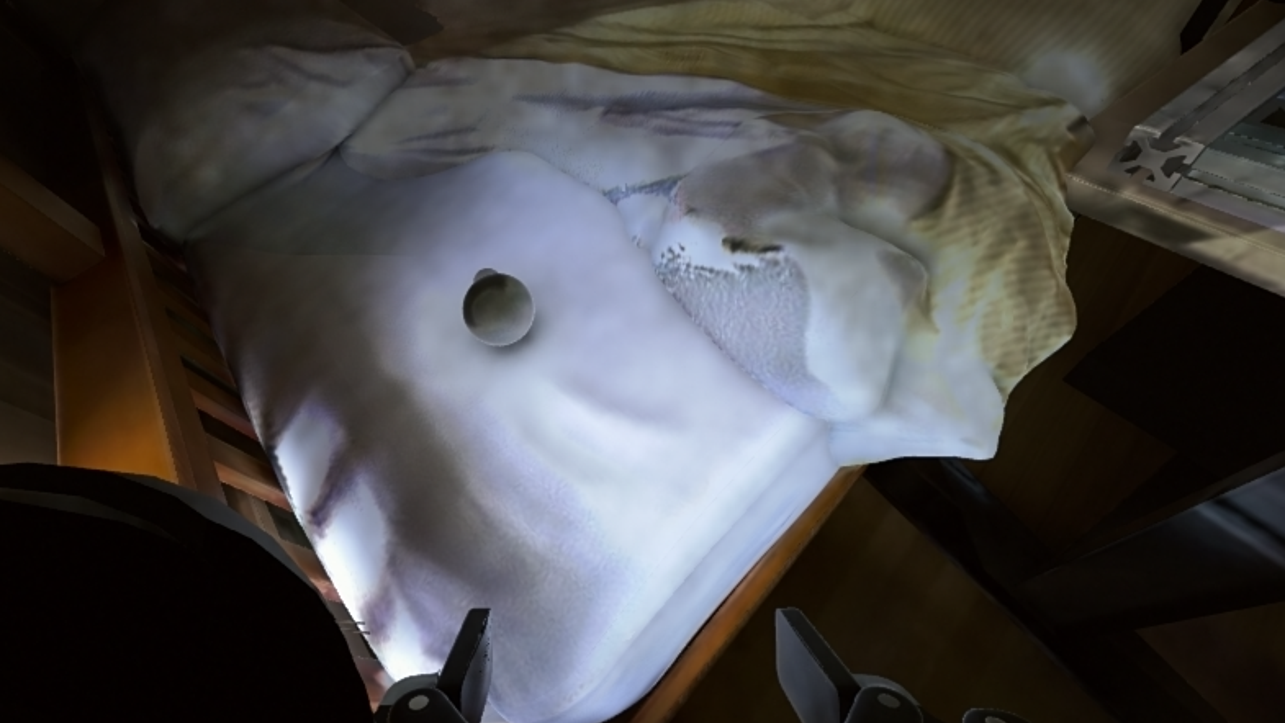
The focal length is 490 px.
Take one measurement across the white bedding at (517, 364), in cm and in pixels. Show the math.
Physical size ~ 35.8 cm
Endpoints: (319, 558), (638, 247)
Apparent size = sqrt((638 - 319)**2 + (558 - 247)**2) = 446 px
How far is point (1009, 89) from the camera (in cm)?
41.8
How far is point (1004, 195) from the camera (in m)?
0.305
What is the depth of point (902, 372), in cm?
33.6
